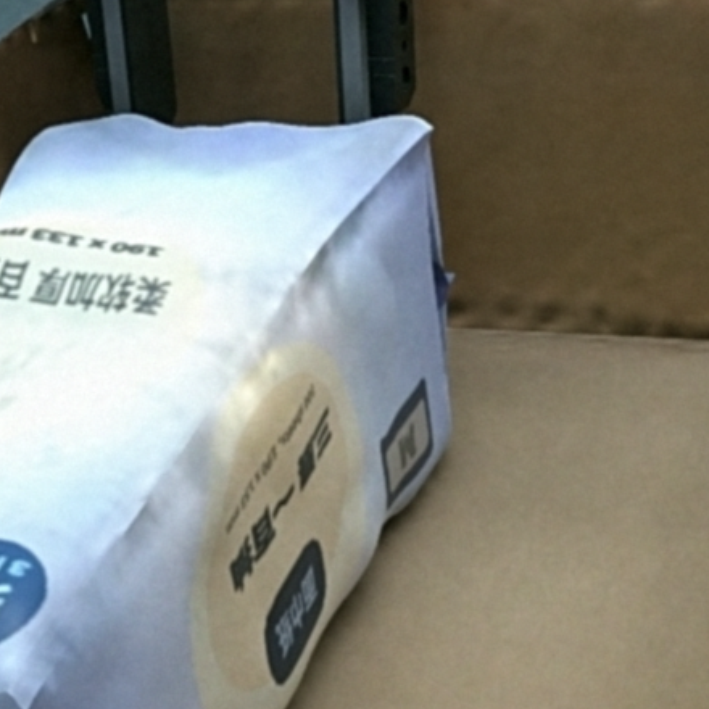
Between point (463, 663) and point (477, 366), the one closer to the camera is point (463, 663).
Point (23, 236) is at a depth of 0.420 m.
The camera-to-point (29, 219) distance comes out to 0.438 m.
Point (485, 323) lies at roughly 0.573 m from the camera.
